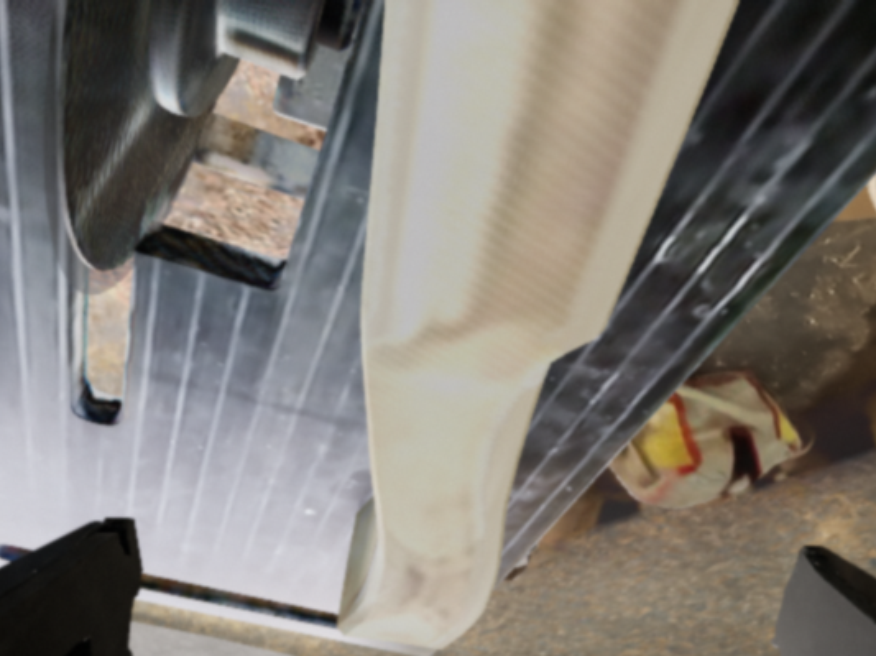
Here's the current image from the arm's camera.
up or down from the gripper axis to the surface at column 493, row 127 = Up.
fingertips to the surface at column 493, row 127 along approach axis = 5.0 cm.
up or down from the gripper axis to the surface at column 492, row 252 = Up.
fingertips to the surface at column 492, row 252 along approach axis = 5.9 cm.
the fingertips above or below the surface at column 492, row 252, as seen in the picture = Below.
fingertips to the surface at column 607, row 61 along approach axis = 4.5 cm.
